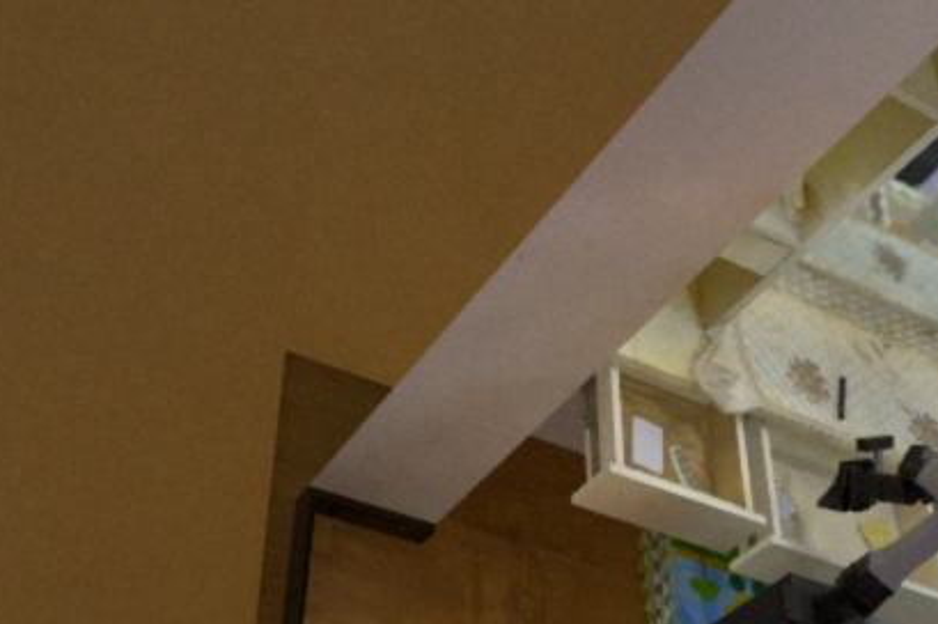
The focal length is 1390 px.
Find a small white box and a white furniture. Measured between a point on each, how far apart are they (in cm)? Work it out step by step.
Small white box: at (645, 446), depth ≈ 268.8 cm
White furniture: at (696, 423), depth ≈ 282.3 cm
Difference in the image plane ≈ 12.3 cm
Depth difference = 282.3 - 268.8 = 13.5 cm
Distance = √(difference in the image plane² + depth difference²) = √(12.3² + 13.5²) = 18.3 cm
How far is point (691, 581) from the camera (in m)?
3.414
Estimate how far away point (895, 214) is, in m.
2.823
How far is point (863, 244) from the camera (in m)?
2.894
